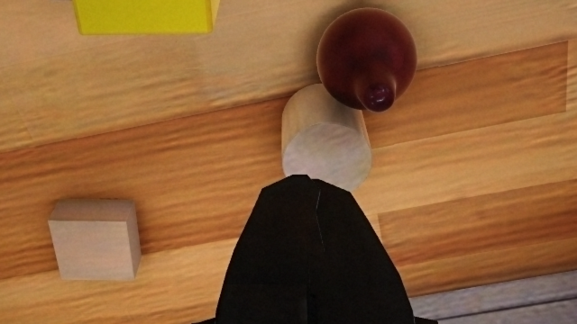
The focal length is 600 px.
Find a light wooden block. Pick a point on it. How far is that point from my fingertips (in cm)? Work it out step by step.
Where the fingertips would meet: at (307, 223), depth: about 13.2 cm
Light wooden block: at (103, 238), depth: about 22.8 cm
Ahead = object depth - fingertip depth = 22.8 - 13.2 = 9.6 cm
Right of the fingertips: about -7.5 cm
Down from the fingertips: about 1.6 cm
Straight-line distance = sqrt(ahead^2 + right^2 + down^2) = sqrt(9.6^2 + (-7.5)^2 + 1.6^2) = 12.3 cm
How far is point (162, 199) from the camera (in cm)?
23.7
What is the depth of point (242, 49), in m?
0.205
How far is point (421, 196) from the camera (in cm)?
23.7
